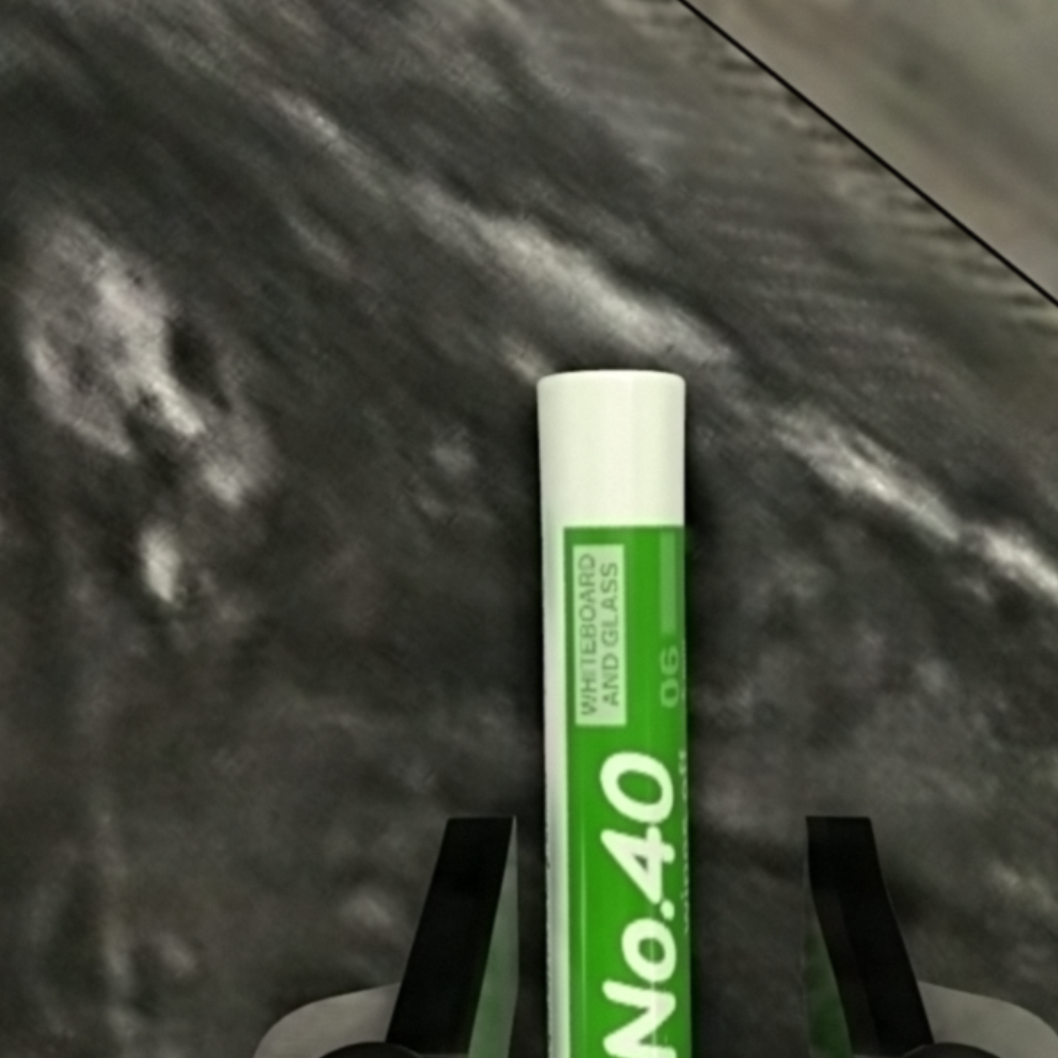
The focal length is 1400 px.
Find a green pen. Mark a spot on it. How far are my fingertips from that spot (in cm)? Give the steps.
Where the fingertips would meet: at (654, 893), depth ≈ 15.6 cm
Green pen: at (592, 491), depth ≈ 16.4 cm
Ahead = object depth − fingertip depth = 16.4 − 15.6 = 0.8 cm
Right of the fingertips ≈ -0.7 cm
Down from the fingertips ≈ -4.4 cm
Total distance = √(ahead² + right² + down²) = √(0.8² + (-0.7)² + (-4.4)²) = 4.5 cm
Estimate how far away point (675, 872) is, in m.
0.16
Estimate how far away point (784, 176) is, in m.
0.19
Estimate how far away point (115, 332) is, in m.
0.18
